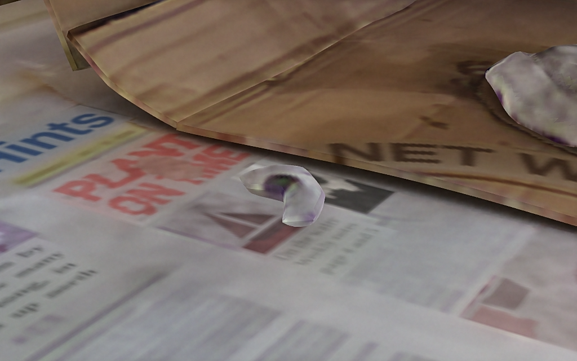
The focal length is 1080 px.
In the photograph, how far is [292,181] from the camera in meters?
0.278

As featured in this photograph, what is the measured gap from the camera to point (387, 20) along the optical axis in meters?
0.472

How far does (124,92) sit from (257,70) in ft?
0.204

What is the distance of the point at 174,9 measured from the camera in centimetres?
40.1

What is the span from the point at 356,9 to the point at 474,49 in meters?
0.066

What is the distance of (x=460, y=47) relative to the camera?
0.428m

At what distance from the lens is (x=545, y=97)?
346 mm

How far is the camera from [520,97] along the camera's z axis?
0.351 m

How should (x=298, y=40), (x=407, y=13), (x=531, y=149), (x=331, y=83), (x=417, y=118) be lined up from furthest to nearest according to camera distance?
(x=407, y=13), (x=298, y=40), (x=331, y=83), (x=417, y=118), (x=531, y=149)

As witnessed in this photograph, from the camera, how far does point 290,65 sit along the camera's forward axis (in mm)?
414

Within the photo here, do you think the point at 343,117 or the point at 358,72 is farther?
the point at 358,72

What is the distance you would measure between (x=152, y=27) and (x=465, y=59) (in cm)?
11.9

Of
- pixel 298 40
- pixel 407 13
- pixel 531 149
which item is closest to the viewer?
pixel 531 149

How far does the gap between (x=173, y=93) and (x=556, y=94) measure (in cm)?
12.6

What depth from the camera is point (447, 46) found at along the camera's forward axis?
429 millimetres

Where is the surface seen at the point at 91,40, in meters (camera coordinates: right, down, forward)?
(-0.066, -0.047, 0.364)

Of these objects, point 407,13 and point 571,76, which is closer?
point 571,76

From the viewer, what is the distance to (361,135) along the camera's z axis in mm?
338

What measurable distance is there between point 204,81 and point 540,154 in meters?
0.121

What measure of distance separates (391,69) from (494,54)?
44 millimetres

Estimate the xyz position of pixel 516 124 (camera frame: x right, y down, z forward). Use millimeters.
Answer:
(74, -18, 349)

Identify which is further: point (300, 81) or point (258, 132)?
point (300, 81)

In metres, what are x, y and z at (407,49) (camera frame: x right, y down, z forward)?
(0.047, -0.052, 0.426)
